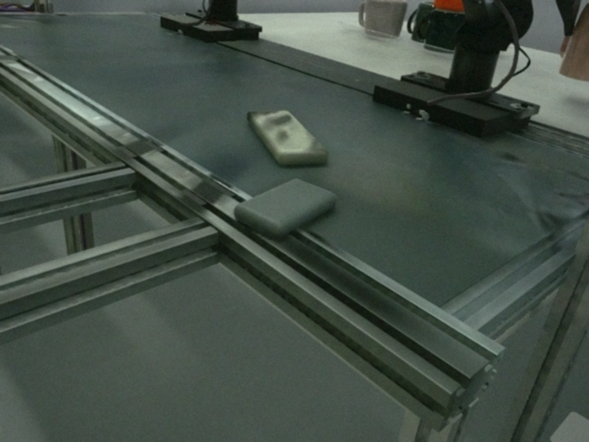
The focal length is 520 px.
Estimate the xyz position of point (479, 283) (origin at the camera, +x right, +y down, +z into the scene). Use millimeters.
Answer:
(134, 45, 378)

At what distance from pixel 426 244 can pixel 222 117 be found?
0.33 metres

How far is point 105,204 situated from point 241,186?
126mm

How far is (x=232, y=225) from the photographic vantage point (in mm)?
422

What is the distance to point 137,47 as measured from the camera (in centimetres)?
94.8

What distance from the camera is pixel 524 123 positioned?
0.74m

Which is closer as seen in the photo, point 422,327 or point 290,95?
point 422,327

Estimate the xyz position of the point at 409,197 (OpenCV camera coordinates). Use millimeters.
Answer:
(106, -22, 484)

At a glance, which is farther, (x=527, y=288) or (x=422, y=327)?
(x=527, y=288)

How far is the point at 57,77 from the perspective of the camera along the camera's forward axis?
2.380 feet

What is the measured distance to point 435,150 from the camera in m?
0.61

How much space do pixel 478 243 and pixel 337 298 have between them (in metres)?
0.14

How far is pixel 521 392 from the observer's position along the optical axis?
508mm

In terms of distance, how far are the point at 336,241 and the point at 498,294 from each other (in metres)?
0.12

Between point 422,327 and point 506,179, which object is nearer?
point 422,327

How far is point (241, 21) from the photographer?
3.769 feet

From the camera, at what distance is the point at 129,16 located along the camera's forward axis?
1.24 m
